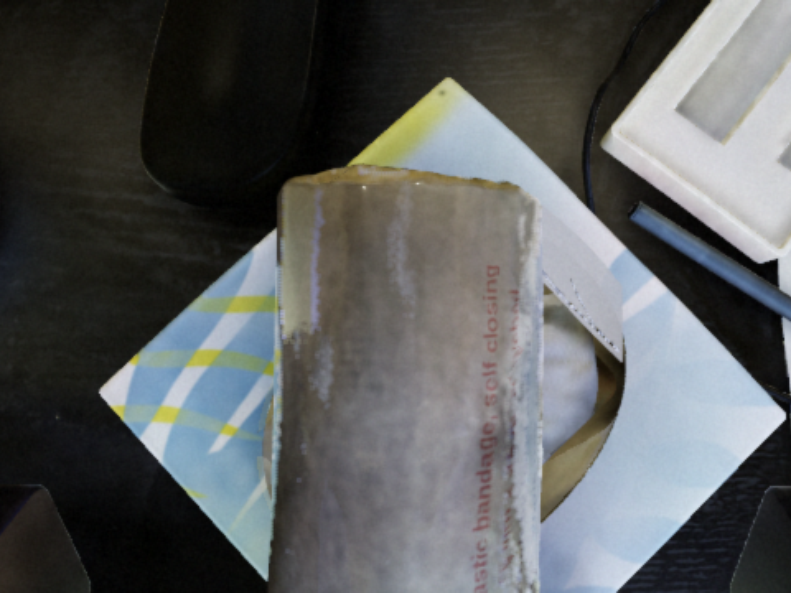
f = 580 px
- L/R of the blue pen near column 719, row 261 w.r.t. gripper: right
- vertical TCP jog to pixel column 470, row 269 in wrist frame: 24 mm up
- pixel column 264, row 178 left or right of hand: left
- the white long box near column 752, row 101 up/down from approach axis (gripper frame): 13 mm up
- sideways move to the white long box near column 752, row 101: 150 mm to the right
- lateral correction for pixel column 470, row 269: 9 mm to the right
- TCP approach distance the white long box near column 752, row 101: 215 mm
